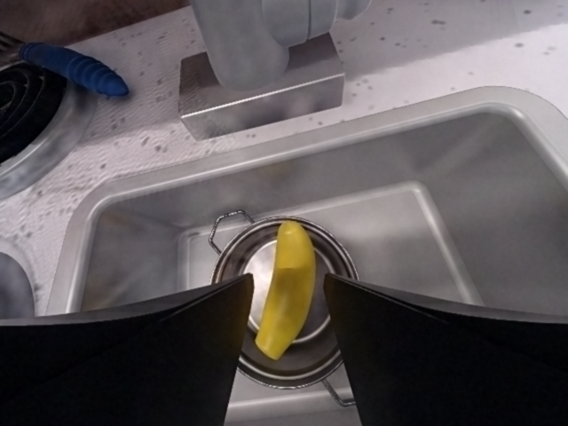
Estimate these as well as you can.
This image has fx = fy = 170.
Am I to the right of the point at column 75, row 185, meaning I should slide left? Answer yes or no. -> Yes.
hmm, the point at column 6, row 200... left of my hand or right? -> left
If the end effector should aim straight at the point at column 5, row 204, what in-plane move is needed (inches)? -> left 7.6, up 1.0
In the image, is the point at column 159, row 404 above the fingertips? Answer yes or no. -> No.
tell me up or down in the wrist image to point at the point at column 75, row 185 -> up
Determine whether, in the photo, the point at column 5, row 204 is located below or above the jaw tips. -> Above.
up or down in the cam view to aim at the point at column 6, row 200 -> up
